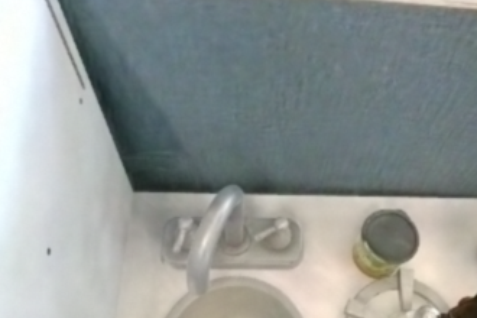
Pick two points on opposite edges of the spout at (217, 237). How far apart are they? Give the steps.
Actual span ≈ 10.0 cm
Edge pixels: (190, 293), (241, 191)
Apparent span = sqrt((241 - 190)^2 + (293 - 191)^2) = 114 px
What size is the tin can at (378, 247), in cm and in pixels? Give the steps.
Actual span ≈ 8.2 cm
Edge pixels: (358, 268), (408, 218)
Apparent span = sqrt((408 - 358)^2 + (268 - 218)^2) = 71 px
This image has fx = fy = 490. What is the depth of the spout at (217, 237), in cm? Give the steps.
Distance from the camera = focal length * actual span / apparent span = 490 * 10.0 / 114 = 43.0 cm
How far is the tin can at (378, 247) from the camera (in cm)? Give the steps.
Distance from the camera = focal length * actual span / apparent span = 490 * 8.2 / 71 = 56.6 cm
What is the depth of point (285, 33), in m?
0.369
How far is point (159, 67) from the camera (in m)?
0.396
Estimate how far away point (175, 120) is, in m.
0.461
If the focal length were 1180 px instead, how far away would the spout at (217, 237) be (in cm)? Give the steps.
Distance from the camera = focal length * actual span / apparent span = 1180 * 10.0 / 114 = 103.5 cm
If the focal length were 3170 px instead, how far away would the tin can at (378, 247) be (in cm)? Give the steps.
Distance from the camera = focal length * actual span / apparent span = 3170 * 8.2 / 71 = 366.1 cm
